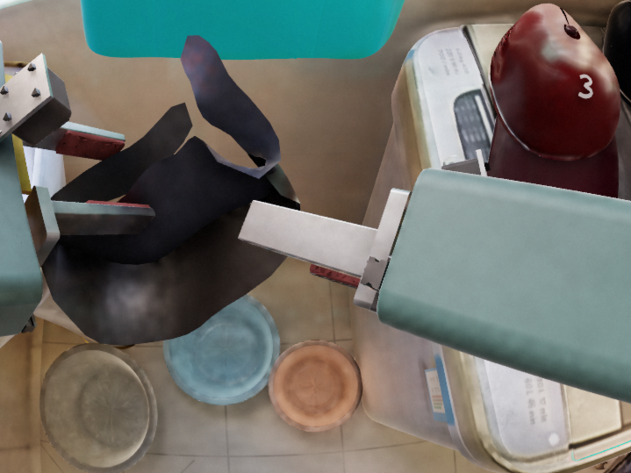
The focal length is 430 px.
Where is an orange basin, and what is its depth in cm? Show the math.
Location: (314, 369)
Endpoints: (268, 385), (362, 385)
Size in pixels = 362 − 268 = 94 px
True size ≈ 22.7 cm
Depth = focal length × true size / size in pixels = 430 × 22.7 / 94 = 103.8 cm
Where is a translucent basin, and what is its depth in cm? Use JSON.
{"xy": [80, 425], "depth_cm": 99.9}
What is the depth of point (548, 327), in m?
0.078
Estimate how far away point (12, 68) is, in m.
0.478
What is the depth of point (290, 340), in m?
1.131
